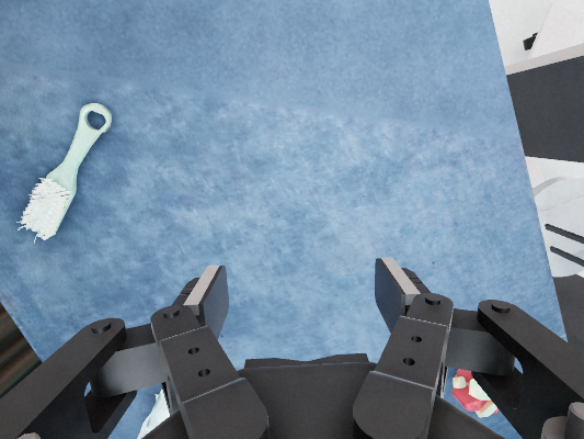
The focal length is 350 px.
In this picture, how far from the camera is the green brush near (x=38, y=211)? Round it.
Looks like 38cm.
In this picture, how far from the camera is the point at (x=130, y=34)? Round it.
Looks like 35cm.
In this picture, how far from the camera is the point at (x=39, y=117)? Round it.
Looks like 37cm.
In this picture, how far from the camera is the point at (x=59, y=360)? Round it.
Looks like 9cm.
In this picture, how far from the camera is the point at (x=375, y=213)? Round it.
Looks like 40cm.
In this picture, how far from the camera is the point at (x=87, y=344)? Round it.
Looks like 10cm.
